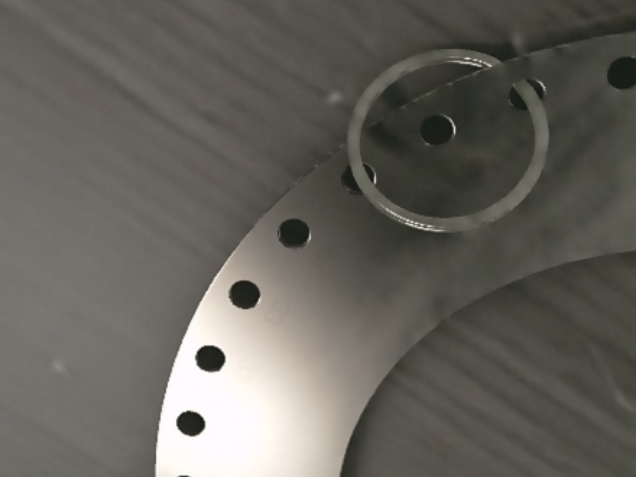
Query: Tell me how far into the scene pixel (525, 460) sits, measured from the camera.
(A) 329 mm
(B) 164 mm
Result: B
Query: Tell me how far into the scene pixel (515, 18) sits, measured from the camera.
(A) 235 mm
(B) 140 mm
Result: B
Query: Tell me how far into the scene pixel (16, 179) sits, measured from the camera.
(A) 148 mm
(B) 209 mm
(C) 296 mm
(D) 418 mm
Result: A
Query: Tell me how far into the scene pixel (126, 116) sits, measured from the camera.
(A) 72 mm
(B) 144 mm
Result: B
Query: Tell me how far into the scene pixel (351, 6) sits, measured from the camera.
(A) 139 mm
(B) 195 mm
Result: A
